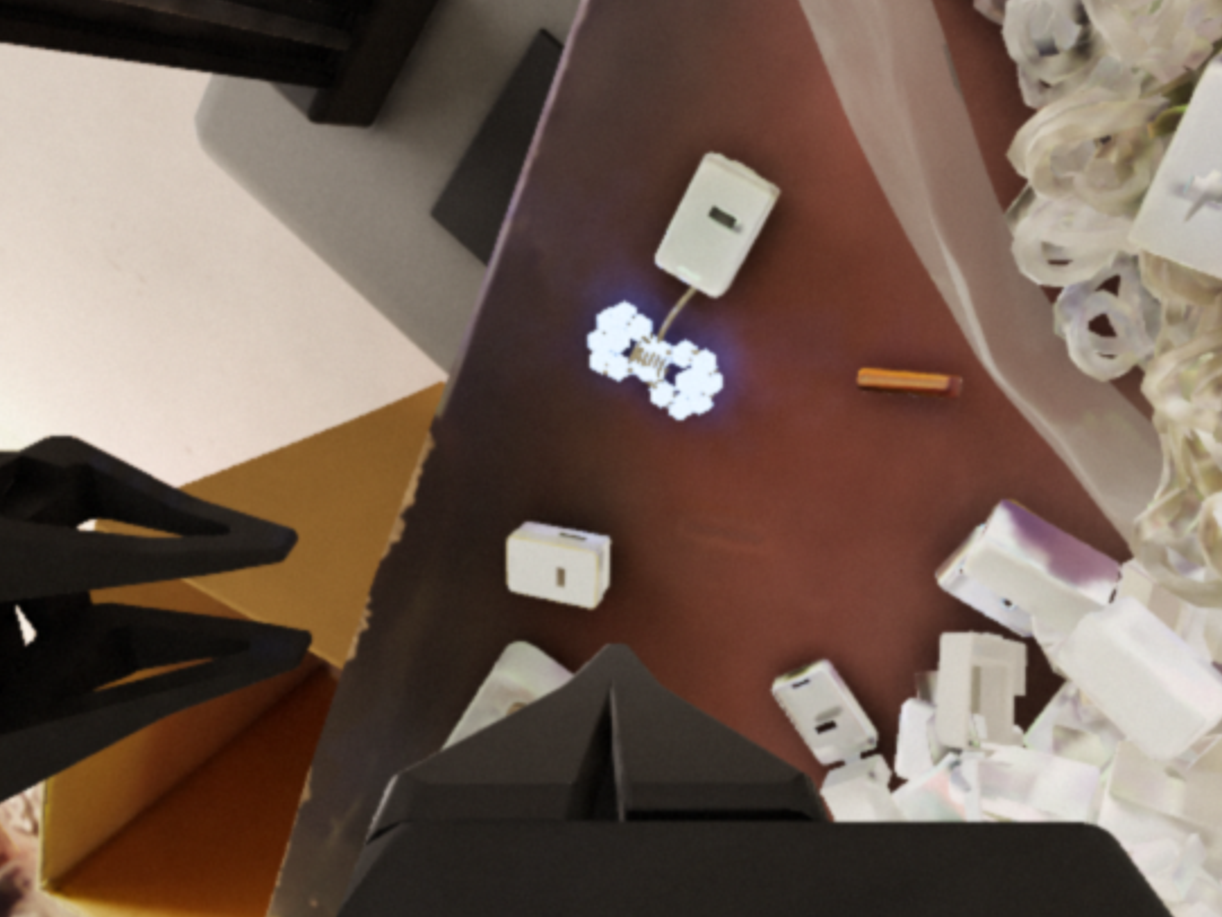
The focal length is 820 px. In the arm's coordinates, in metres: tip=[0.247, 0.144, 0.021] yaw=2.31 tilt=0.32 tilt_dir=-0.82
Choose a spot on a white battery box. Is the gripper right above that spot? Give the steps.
White battery box: pixel (726, 184)
Spot straight below the gripper: (714, 513)
Offset right in the picture ≈ 0.003 m
Offset up in the picture ≈ 0.088 m
Picture right, in the arm's axes = (cos(yaw), sin(yaw)) = (cos(2.31), sin(2.31)) = (-0.674, 0.739)
Picture up, in the arm's axes = (-sin(yaw), cos(yaw)) = (-0.739, -0.674)
Move = offset right · picture right + offset up · picture up = 0.003 · (-0.674, 0.739) + 0.088 · (-0.739, -0.674) = (-0.067, -0.057) m
Goal = tip + move = (0.247, 0.144) + (-0.067, -0.057) = (0.180, 0.087) m
Distance to move = √((-0.067)² + (-0.057)²) = 0.088 m
Lined up (within 0.02 m)? 0.088 ≥ 0.02, so no
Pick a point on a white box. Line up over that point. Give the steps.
White box: pixel (868, 775)
Spot straight below the gripper: (714, 513)
Offset right in the picture ≈ 0.049 m
Offset up in the picture ≈ -0.064 m
Picture right, in the arm's axes = (cos(yaw), sin(yaw)) = (cos(2.31), sin(2.31)) = (-0.674, 0.739)
Picture up, in the arm's axes = (-sin(yaw), cos(yaw)) = (-0.739, -0.674)
Move = offset right · picture right + offset up · picture up = 0.049 · (-0.674, 0.739) + (-0.064) · (-0.739, -0.674) = (0.014, 0.079) m
Goal = tip + move = (0.247, 0.144) + (0.014, 0.079) = (0.261, 0.223) m
Distance to move = √(0.014² + 0.079²) = 0.080 m
Lined up before moving (within 0.02 m)? 0.080 ≥ 0.02, so no
